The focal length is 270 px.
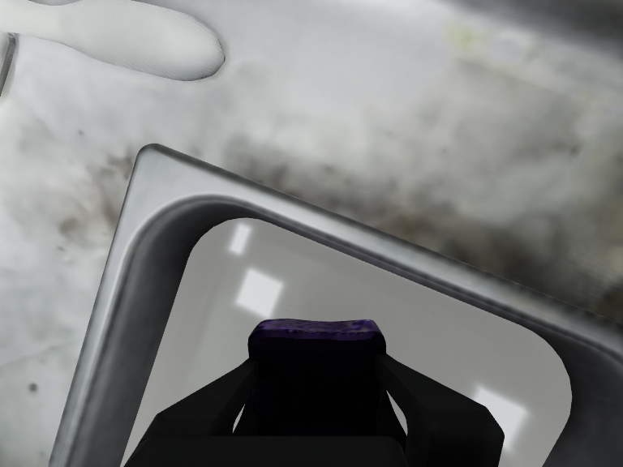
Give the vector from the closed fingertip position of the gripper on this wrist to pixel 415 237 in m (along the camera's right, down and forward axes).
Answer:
(0.062, -0.064, 0.018)

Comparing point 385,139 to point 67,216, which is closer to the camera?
point 385,139

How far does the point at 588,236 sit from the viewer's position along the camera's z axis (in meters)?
0.152

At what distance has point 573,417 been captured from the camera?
0.452 ft

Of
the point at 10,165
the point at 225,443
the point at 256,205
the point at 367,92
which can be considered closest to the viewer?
the point at 225,443

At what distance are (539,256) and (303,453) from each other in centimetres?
16.6

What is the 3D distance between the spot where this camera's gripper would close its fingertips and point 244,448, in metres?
0.086

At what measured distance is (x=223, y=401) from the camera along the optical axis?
8.7 centimetres

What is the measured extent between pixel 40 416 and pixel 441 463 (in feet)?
1.027

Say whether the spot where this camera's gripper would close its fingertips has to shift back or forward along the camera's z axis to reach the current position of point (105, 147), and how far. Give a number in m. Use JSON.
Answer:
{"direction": "forward", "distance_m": 0.039}

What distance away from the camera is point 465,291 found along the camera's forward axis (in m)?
0.109

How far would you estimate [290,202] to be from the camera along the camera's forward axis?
11.8 centimetres

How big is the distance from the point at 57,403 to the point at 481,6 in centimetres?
39.7

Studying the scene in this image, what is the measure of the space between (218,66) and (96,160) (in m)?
0.115

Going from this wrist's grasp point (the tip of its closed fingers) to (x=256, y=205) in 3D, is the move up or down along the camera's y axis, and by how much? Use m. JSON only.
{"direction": "up", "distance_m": 0.079}

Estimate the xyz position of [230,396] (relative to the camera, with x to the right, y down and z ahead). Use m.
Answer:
(-0.027, 0.054, 0.090)

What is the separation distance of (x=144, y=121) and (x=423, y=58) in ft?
0.580

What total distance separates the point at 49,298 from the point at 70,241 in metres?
0.052

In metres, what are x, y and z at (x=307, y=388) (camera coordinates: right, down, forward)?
(-0.002, 0.072, 0.126)

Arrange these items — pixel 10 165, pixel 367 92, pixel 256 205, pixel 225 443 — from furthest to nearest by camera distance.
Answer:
pixel 10 165 → pixel 367 92 → pixel 256 205 → pixel 225 443

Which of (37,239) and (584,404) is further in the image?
(37,239)

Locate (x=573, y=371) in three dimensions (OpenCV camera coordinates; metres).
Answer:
(0.129, 0.068, 0.135)

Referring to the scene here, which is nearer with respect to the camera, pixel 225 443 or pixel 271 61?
pixel 225 443

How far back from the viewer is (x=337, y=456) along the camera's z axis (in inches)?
2.71

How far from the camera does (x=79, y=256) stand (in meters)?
0.211

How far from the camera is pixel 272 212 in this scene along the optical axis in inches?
4.71

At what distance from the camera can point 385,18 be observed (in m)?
0.147
